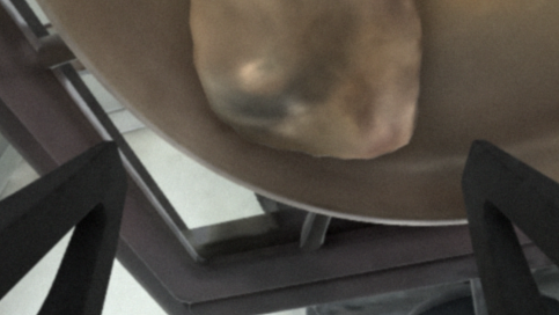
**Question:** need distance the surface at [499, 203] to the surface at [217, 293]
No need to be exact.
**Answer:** about 19 cm

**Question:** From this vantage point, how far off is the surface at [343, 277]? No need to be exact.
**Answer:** about 25 cm

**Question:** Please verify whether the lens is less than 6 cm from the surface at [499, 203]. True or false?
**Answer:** false

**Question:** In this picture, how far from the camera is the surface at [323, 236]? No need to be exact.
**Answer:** about 23 cm

